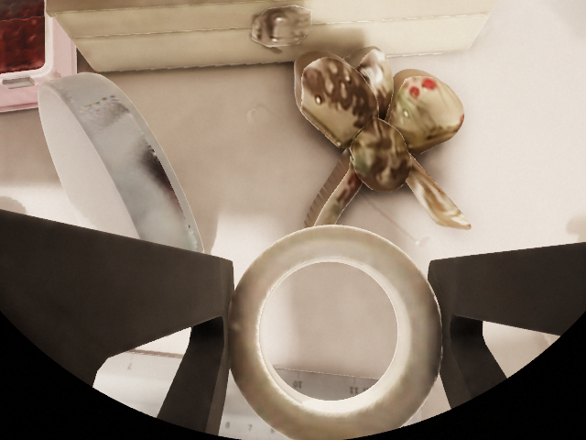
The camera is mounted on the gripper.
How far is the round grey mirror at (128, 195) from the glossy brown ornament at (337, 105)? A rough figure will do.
roughly 0.13 metres
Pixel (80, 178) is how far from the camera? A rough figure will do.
Around 0.17 metres.
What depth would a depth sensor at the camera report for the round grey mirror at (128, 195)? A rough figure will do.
Depth: 0.13 metres.
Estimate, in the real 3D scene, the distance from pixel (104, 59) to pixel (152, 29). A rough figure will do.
They're about 0.04 metres apart.
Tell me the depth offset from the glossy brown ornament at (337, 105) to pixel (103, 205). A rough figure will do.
Looks like -0.07 metres.
